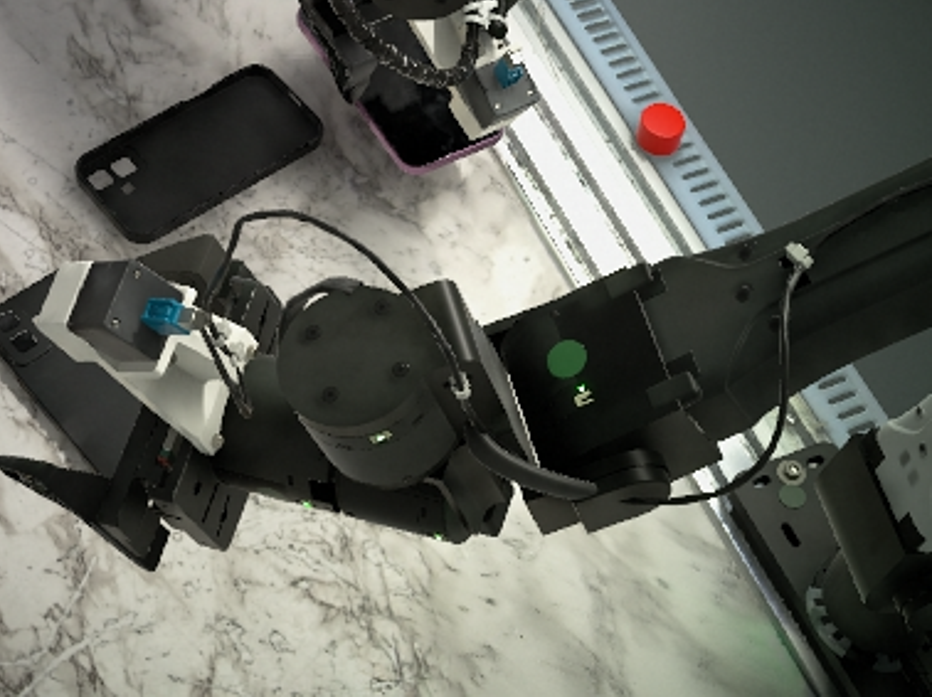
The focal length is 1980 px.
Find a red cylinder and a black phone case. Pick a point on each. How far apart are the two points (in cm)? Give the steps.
Red cylinder: pixel (662, 139), depth ≈ 122.8 cm
Black phone case: pixel (225, 141), depth ≈ 123.1 cm
Difference across the image ≈ 27.1 cm
Depth difference = 123.1 - 122.8 = 0.3 cm
Total distance = sqrt(difference across the image^2 + depth difference^2) = sqrt(27.1^2 + 0.3^2) = 27.1 cm
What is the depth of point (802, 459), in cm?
110.8
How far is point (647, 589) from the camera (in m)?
1.083
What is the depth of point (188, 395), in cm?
78.1
